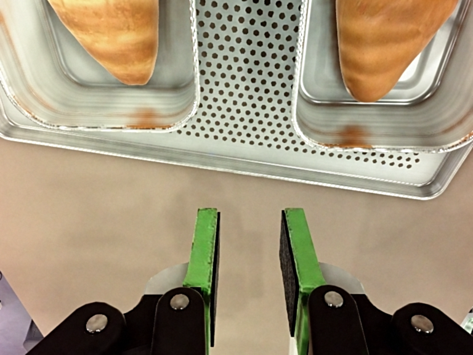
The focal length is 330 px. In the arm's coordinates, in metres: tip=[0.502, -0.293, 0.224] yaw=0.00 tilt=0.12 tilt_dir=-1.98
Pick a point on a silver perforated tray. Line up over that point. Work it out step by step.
Silver perforated tray: pixel (204, 153)
Spot straight below the gripper: (252, 81)
Gap right in the image ≈ -0.042 m
Gap up in the image ≈ -0.067 m
Image right, in the arm's axes = (cos(yaw), sin(yaw)) = (cos(0.00), sin(0.00)) = (1.000, 0.000)
Image up, in the arm's axes = (-sin(yaw), cos(yaw)) = (0.000, 1.000)
Move = gap right × image right + gap up × image up = -0.042 × (1.000, 0.000) + (-0.067) × (0.000, 1.000) = (-0.042, -0.067) m
Goal = tip + move = (0.502, -0.293) + (-0.042, -0.067) = (0.460, -0.360) m
Distance to move = √((-0.042)² + (-0.067)²) = 0.079 m
Lined up before the move (within 0.02 m)? 0.079 ≥ 0.02, so no
